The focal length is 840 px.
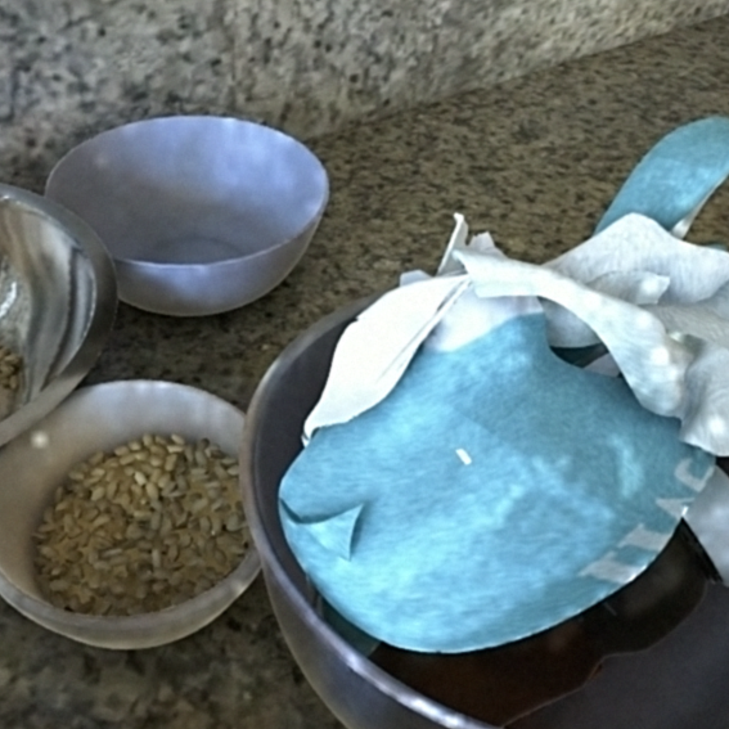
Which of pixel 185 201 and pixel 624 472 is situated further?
pixel 185 201

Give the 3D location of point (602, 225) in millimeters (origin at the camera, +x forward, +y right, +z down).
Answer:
(306, 79, -45)

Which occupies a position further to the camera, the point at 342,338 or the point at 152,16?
the point at 152,16

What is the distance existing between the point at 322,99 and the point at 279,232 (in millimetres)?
165

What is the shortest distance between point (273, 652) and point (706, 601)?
17.6 centimetres

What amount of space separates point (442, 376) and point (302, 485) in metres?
0.051

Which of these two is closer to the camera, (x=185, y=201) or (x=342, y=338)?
(x=342, y=338)

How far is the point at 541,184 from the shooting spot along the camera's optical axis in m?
0.668

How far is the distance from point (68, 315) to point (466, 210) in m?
0.305

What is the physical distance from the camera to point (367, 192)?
64.3 cm

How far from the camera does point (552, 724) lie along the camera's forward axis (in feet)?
1.126

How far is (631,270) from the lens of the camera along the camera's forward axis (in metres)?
0.267

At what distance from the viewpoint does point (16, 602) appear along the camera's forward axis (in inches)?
11.53

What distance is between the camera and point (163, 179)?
0.578 m

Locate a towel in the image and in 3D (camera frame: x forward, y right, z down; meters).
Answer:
(604, 400), at (0.236, 0.063, 0.011)

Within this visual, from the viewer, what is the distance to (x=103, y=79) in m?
0.555

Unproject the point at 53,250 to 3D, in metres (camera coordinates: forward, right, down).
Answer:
(0.463, -0.174, -0.064)

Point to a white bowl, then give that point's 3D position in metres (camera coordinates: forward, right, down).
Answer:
(154, 180), at (0.576, -0.143, -0.123)

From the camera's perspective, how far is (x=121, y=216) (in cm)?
56.1
